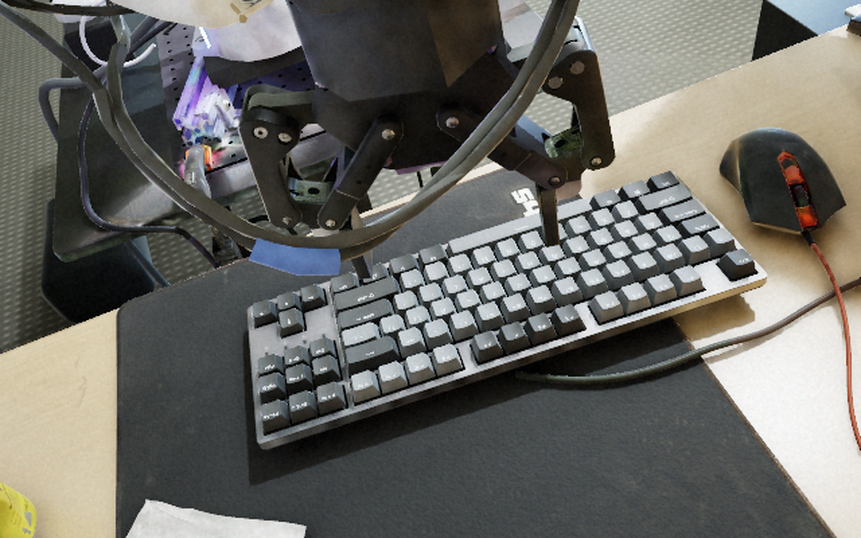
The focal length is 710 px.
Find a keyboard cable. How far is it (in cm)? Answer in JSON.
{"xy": [677, 362], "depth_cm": 46.8}
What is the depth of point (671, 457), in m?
0.432
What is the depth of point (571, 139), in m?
0.304
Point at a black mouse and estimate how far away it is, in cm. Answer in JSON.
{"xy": [811, 193], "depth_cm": 52.4}
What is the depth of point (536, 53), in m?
0.221
